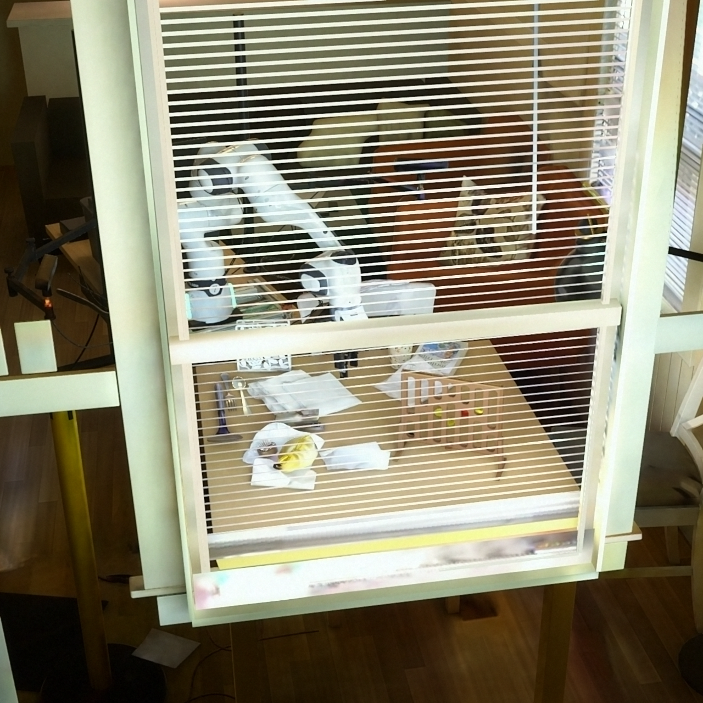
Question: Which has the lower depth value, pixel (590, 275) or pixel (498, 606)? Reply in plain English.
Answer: That's pixel (590, 275).

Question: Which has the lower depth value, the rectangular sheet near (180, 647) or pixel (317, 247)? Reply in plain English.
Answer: That's the rectangular sheet near (180, 647).

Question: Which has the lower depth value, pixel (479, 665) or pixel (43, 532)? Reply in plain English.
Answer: That's pixel (479, 665).

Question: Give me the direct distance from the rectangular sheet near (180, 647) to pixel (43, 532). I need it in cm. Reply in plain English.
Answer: Approximately 79 cm.

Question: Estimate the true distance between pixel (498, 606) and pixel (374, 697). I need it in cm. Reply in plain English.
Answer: About 54 cm apart.

